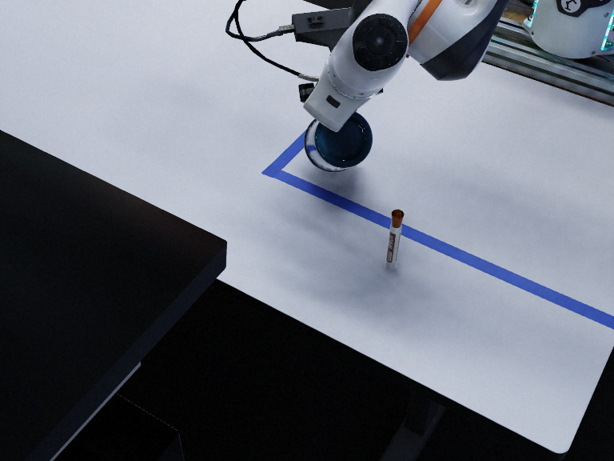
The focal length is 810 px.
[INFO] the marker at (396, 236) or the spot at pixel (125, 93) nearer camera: The marker at (396, 236).
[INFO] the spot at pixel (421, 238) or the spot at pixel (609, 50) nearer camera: The spot at pixel (421, 238).
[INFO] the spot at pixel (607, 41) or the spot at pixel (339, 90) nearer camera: The spot at pixel (339, 90).
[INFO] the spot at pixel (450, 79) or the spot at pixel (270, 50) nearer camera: The spot at pixel (450, 79).
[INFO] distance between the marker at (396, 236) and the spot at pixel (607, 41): 0.7 meters.
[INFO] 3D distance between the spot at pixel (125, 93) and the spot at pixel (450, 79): 0.7 meters.
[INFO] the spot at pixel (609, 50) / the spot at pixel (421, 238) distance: 0.6 meters.
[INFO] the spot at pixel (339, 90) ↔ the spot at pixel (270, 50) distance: 0.6 meters.
